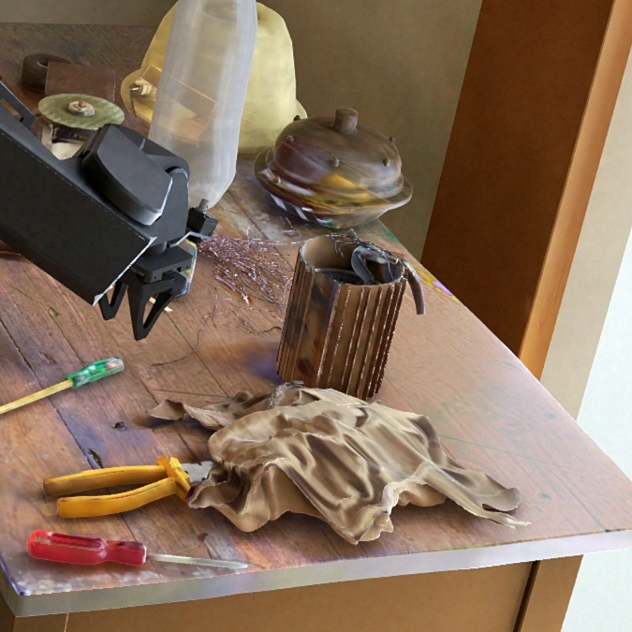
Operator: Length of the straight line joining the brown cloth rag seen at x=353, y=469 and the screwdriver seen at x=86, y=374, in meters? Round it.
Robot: 0.3 metres
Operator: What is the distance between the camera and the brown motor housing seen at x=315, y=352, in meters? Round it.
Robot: 2.4 metres
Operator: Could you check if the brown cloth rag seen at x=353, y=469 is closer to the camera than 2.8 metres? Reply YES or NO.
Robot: YES
